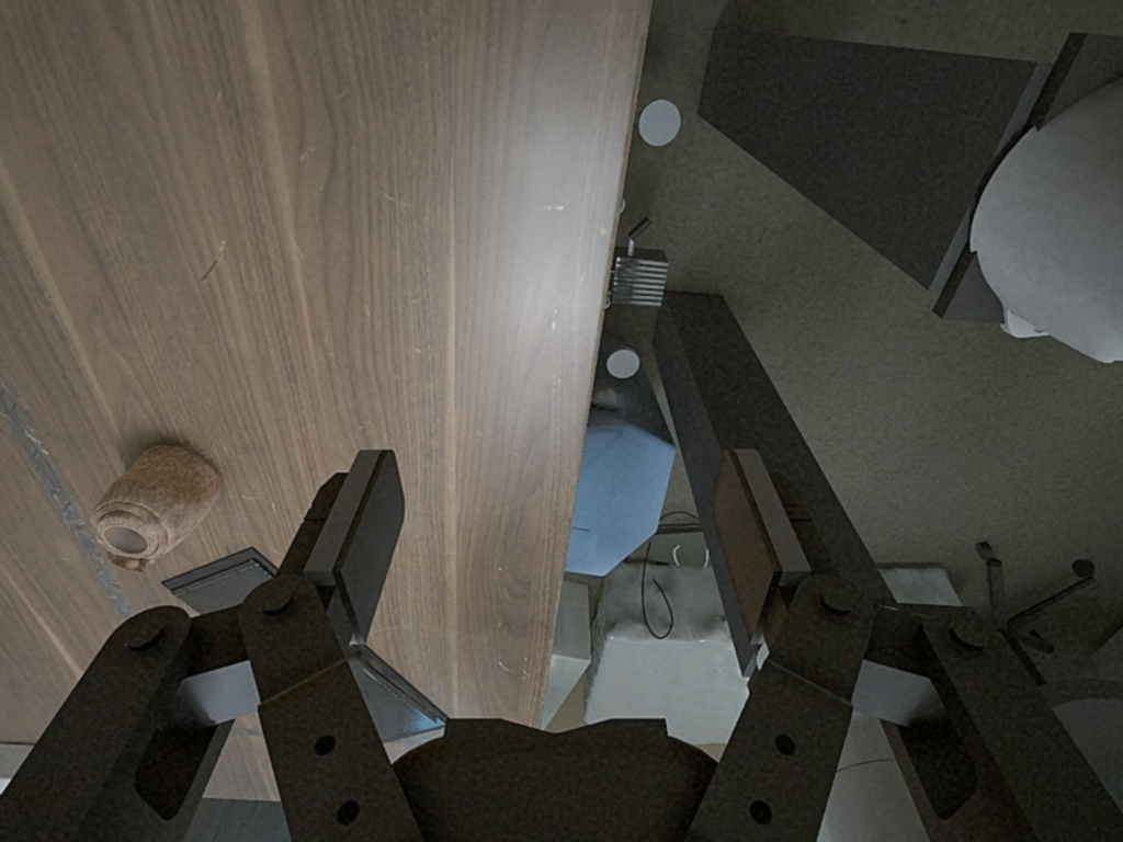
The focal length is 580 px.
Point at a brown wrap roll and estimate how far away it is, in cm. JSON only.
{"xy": [131, 538], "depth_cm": 46.2}
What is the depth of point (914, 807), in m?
0.48
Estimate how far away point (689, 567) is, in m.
1.82
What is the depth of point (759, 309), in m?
1.36
